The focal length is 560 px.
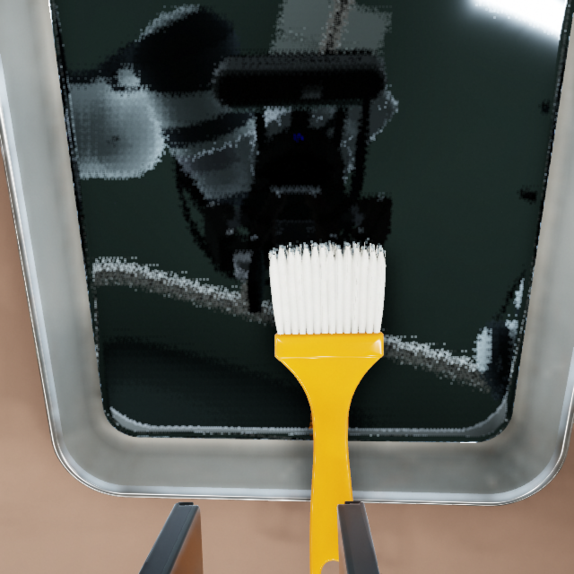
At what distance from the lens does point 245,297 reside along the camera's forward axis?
0.227 meters

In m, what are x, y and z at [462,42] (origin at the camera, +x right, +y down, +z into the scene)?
(0.061, -0.085, 0.192)

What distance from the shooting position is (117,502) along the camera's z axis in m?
0.266

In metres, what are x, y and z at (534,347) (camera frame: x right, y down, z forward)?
(0.101, 0.025, 0.226)

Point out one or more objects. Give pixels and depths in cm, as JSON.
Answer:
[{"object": "brush", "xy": [311, 304], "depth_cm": 21.8}]

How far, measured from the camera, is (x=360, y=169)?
8.19 inches

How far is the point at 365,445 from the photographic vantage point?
0.808ft

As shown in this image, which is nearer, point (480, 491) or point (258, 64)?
point (258, 64)

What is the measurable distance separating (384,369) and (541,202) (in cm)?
9.0

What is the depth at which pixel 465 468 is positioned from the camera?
0.237m

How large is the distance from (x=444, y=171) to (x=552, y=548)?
192 mm

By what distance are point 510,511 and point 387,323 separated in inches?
4.53

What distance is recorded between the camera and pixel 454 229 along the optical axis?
0.704ft

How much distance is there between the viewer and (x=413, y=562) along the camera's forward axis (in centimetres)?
27.3

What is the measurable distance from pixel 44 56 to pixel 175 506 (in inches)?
6.22

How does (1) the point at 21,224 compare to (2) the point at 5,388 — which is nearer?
(1) the point at 21,224

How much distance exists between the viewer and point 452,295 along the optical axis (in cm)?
22.4

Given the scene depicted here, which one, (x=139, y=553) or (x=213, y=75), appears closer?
(x=213, y=75)
